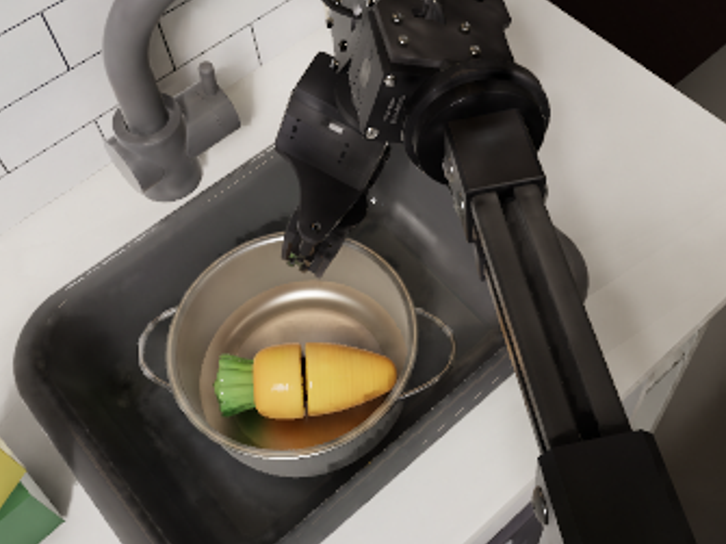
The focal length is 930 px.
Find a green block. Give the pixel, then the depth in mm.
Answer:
(20, 527), 385 mm

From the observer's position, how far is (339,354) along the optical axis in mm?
463

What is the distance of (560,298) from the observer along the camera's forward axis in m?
0.240

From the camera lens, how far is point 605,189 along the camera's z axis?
1.536ft

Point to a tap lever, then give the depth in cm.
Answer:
(206, 70), 45.0 cm

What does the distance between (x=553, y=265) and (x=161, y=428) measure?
30.0 centimetres

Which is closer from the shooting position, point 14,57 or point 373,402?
point 14,57

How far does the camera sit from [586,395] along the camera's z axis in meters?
0.228

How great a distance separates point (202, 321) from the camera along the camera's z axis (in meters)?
0.486

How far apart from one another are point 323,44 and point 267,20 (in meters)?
0.041

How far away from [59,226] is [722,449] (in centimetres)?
73.7

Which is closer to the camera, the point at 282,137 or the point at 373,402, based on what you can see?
the point at 282,137

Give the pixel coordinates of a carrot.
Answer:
[321,386]

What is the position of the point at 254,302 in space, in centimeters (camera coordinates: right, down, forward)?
(-5.9, 1.6, 51.3)

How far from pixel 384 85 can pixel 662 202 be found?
0.231 m

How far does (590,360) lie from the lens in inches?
8.98

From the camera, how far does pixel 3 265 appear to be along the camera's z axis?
47.6 cm

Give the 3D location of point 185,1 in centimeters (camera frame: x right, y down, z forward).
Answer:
(-8.8, -13.5, 45.9)

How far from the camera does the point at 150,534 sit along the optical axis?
398 millimetres
